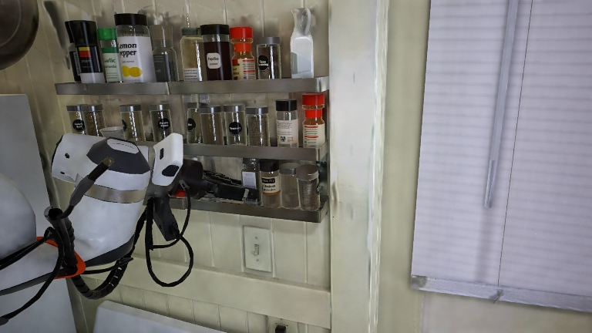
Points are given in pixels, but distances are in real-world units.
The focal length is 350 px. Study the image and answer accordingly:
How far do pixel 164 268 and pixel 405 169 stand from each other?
0.675 metres

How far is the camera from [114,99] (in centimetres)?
86.1

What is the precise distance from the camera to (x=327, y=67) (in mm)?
682

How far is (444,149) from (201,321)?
78.3 cm

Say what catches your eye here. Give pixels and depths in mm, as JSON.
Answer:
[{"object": "red lid jar", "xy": [314, 139], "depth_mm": 678}, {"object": "grey lid jar", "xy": [269, 62], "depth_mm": 641}, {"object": "white bottle", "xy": [298, 61], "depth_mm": 630}, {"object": "black lid spice jar", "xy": [216, 51], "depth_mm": 660}, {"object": "black lid grinder", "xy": [82, 44], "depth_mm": 749}]

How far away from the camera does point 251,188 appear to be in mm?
714

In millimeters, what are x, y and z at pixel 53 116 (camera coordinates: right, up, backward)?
(-649, 133, -938)

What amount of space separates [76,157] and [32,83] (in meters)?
0.602

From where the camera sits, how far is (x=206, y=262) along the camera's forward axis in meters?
0.913

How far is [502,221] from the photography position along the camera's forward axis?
2.475 feet

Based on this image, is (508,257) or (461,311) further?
(461,311)

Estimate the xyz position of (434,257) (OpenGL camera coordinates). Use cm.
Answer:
(32.5, -21.3, -82.4)

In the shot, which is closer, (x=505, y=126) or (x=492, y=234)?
(x=505, y=126)

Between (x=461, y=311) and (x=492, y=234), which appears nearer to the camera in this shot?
(x=492, y=234)

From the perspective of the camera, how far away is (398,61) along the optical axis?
746 millimetres

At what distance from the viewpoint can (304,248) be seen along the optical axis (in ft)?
2.661

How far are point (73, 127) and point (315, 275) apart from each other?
0.666 meters

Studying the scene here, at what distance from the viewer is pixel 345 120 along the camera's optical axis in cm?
67.4
